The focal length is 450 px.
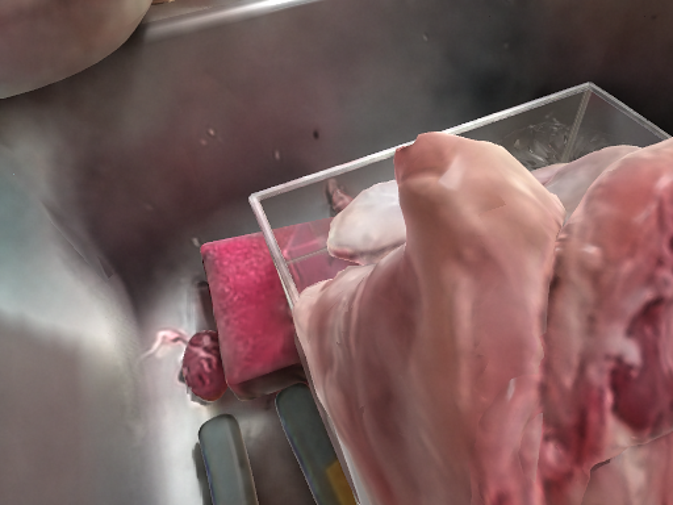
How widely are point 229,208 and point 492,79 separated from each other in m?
0.179

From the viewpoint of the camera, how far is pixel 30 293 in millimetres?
175

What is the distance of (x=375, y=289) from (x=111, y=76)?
6.28 inches

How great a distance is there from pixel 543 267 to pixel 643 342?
0.136ft

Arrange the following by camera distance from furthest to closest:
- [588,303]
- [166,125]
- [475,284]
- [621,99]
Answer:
[621,99] > [166,125] > [588,303] > [475,284]

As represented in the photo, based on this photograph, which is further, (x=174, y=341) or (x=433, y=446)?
(x=174, y=341)

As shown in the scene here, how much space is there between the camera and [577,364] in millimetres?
105

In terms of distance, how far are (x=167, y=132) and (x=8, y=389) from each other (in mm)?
128

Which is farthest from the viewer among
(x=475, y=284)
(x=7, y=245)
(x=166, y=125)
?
(x=166, y=125)

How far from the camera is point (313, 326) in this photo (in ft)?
0.446

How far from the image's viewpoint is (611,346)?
0.107 metres

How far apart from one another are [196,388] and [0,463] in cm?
9.0

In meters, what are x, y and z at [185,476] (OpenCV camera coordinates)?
(-0.065, 0.096, 0.192)

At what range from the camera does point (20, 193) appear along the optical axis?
174mm

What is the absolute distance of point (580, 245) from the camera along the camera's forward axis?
107mm

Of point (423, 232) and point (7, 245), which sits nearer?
point (423, 232)

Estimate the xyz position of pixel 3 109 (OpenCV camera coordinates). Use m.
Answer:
(-0.123, -0.053, 0.165)

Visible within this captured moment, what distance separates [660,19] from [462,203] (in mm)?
256

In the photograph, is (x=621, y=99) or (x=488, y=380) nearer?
(x=488, y=380)

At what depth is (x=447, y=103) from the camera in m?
0.274

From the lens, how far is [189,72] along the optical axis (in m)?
0.205

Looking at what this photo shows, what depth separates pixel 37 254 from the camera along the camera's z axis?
18.1 cm

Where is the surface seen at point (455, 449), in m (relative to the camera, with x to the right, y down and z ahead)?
(0.022, 0.036, 0.082)
